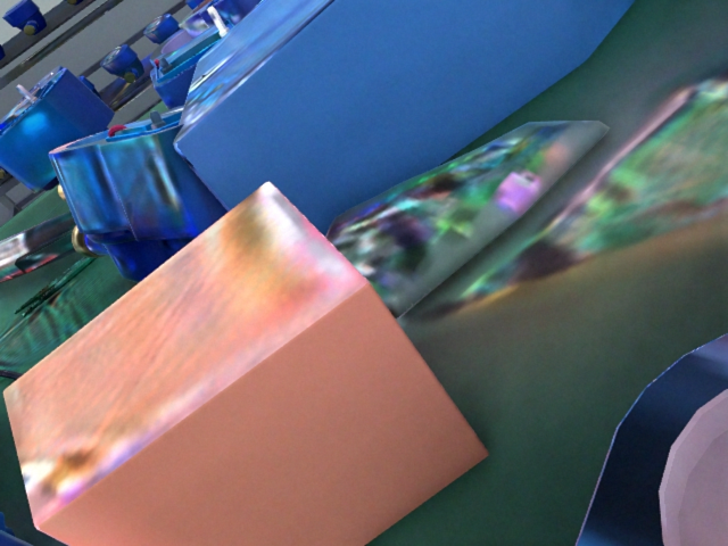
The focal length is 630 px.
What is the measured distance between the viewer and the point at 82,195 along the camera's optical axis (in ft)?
1.310

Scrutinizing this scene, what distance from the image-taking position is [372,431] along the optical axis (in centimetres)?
21.9

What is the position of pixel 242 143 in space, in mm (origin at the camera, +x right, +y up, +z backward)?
(-68, 72, -351)

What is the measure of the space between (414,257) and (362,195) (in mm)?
84

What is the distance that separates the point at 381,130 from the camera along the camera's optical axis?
377 millimetres

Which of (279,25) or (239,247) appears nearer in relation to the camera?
(239,247)

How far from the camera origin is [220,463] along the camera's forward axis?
20.0cm

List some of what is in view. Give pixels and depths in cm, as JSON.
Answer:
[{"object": "orange box", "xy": [242, 332], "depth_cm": 19.9}]

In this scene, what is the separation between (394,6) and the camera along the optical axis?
34.2 centimetres

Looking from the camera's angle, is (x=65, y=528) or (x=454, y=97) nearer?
(x=65, y=528)

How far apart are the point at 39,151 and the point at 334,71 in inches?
15.16

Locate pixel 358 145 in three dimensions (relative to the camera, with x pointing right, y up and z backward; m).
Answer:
(-0.003, 0.077, -0.377)

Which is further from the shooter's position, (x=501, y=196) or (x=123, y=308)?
(x=501, y=196)

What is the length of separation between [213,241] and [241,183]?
0.404 ft

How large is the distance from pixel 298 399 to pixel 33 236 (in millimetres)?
472

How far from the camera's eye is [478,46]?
1.220 ft

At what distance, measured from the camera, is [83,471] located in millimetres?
192

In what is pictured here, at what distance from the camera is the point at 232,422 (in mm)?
193
